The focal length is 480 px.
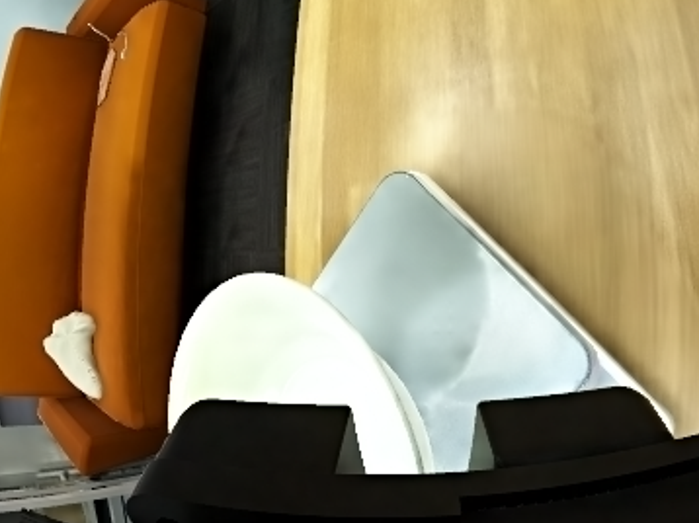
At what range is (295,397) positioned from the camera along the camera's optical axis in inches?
9.01

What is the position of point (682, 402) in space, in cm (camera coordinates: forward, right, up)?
(17.5, 14.7, -7.0)

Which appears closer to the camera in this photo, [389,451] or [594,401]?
[594,401]

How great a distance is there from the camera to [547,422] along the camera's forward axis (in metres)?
0.044

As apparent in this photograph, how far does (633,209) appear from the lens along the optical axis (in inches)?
7.60

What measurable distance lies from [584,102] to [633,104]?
0.026 m

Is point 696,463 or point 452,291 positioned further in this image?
point 452,291

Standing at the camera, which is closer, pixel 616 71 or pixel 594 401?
pixel 594 401

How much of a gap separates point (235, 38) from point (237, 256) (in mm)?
900

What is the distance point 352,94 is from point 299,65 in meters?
0.072

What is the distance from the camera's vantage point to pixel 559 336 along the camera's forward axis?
193mm

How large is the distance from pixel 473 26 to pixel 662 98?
122mm

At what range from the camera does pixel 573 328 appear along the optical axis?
0.635 ft

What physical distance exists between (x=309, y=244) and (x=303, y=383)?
0.136 meters

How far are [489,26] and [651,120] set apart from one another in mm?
112

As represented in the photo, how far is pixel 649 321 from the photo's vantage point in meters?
0.188

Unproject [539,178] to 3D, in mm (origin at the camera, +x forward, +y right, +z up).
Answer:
(226, 96, 41)

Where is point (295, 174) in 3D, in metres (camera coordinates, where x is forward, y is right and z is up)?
(0.355, -0.041, 0.064)

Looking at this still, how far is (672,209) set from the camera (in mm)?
180

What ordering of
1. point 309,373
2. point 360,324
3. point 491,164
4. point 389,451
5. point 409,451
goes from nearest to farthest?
point 409,451 < point 389,451 < point 309,373 < point 491,164 < point 360,324

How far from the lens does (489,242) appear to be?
228mm

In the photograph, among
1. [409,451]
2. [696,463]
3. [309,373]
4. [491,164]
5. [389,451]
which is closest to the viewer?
[696,463]

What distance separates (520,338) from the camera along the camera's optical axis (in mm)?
206
